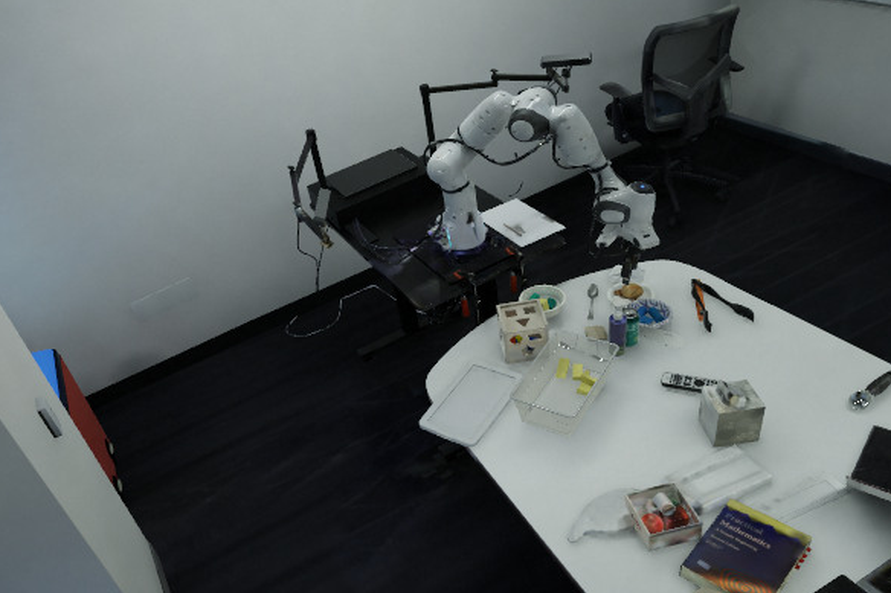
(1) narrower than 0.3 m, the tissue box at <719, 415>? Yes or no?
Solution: yes
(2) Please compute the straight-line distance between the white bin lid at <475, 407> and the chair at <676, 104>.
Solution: 2.44 m
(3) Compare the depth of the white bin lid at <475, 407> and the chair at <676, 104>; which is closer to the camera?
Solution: the white bin lid
